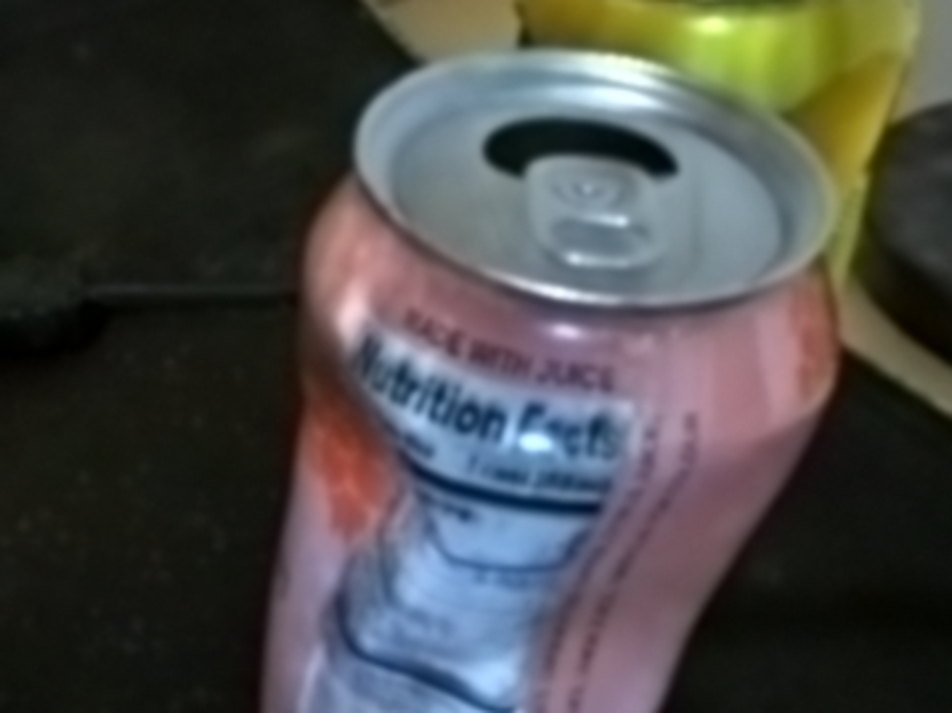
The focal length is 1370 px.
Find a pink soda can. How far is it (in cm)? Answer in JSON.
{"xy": [460, 610], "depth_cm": 16.0}
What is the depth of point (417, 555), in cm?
16.0
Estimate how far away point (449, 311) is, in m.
0.143
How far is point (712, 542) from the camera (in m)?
0.161
